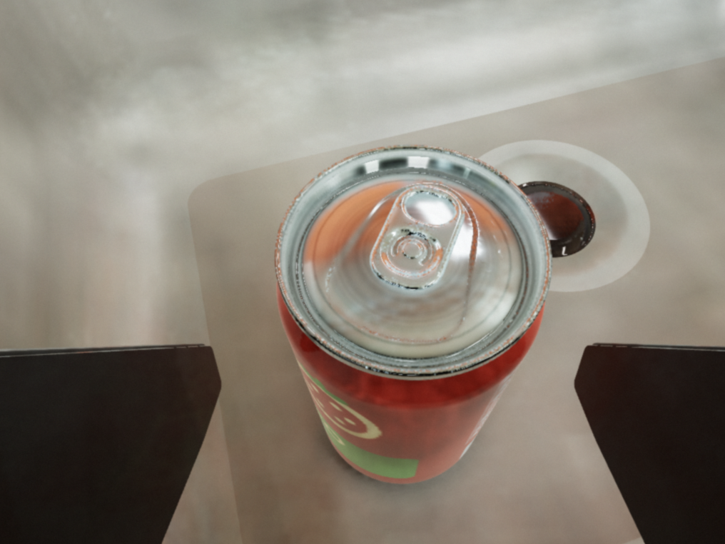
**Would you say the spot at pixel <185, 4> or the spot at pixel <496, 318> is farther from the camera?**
spot at pixel <185, 4>

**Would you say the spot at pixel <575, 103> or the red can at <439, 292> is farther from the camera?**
spot at pixel <575, 103>

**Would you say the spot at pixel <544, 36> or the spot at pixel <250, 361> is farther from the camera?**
spot at pixel <544, 36>

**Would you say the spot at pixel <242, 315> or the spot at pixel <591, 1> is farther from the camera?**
spot at pixel <591, 1>

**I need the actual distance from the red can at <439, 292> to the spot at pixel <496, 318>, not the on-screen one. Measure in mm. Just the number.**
12

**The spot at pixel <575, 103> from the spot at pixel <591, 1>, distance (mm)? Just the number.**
58

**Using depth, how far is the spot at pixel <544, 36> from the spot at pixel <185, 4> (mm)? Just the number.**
183

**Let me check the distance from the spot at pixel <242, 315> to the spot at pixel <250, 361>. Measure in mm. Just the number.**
21

